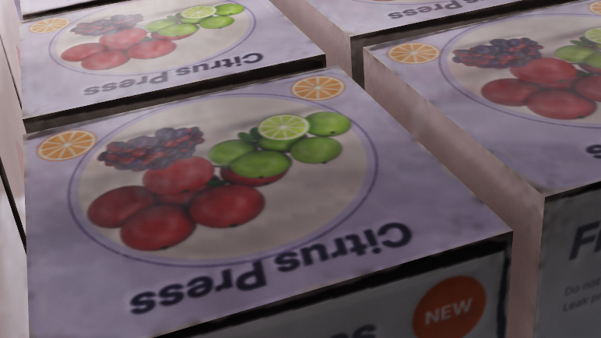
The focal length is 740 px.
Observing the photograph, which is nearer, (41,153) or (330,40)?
(41,153)

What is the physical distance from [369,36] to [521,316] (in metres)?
0.120

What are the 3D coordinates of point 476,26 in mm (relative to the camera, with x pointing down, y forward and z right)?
(-52, 269, 64)

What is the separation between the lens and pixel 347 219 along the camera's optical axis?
0.588 ft

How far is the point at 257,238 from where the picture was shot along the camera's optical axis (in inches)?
6.92

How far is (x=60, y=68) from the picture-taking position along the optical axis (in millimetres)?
277

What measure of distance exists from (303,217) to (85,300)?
54 mm

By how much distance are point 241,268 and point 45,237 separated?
5.3 centimetres

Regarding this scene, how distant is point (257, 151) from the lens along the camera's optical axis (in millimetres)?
211

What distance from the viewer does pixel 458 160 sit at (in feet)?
0.697

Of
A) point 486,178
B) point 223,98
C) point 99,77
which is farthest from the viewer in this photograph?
point 99,77

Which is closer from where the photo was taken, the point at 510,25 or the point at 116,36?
the point at 510,25

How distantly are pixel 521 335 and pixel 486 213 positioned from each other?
0.046m

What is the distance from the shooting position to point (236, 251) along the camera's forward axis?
0.565 feet

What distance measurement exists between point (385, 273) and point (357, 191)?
0.103ft

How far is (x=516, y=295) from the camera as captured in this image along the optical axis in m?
0.200

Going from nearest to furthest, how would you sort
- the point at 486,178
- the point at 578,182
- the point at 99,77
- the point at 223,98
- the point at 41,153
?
1. the point at 578,182
2. the point at 486,178
3. the point at 41,153
4. the point at 223,98
5. the point at 99,77

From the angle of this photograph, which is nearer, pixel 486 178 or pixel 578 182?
pixel 578 182

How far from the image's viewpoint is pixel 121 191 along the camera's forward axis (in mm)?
199

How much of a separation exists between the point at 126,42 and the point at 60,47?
27 mm

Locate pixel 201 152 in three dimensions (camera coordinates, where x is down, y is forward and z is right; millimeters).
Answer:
(-5, 214, -29)

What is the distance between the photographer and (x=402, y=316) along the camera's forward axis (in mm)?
171

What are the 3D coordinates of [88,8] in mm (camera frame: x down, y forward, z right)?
(-77, 350, -101)
